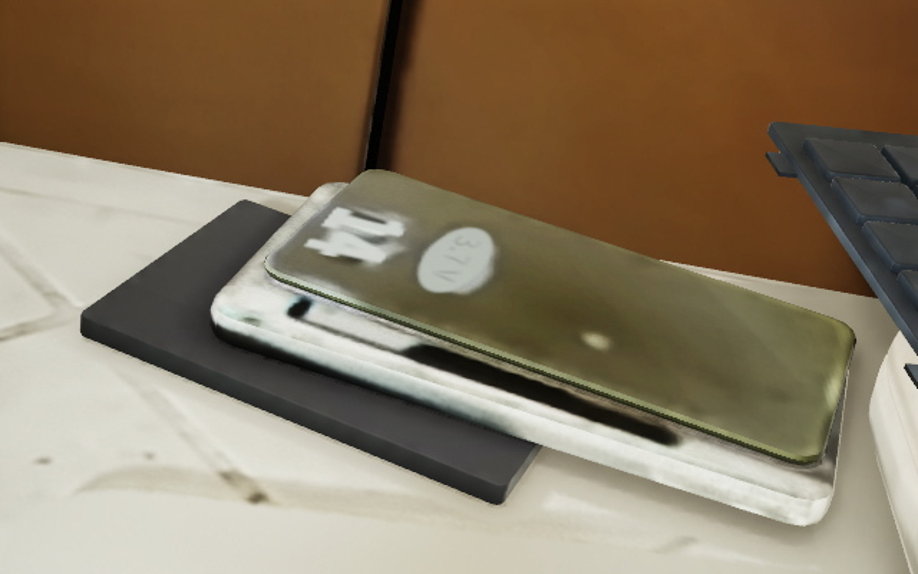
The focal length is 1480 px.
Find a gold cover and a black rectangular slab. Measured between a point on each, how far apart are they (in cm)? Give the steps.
Gold cover: at (772, 368), depth ~ 30.0 cm
Black rectangular slab: at (177, 312), depth ~ 30.0 cm
Difference across the image ~ 12.1 cm
Depth difference = 30.0 - 30.0 = 0.0 cm
Straight-line distance = sqrt(difference across the image**2 + depth difference**2) = sqrt(12.1**2 + 0.0**2) = 12.1 cm
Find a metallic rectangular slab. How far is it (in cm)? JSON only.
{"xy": [382, 365], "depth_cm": 28.4}
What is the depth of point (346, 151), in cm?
45.6
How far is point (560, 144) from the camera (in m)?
0.45
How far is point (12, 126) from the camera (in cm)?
45.8
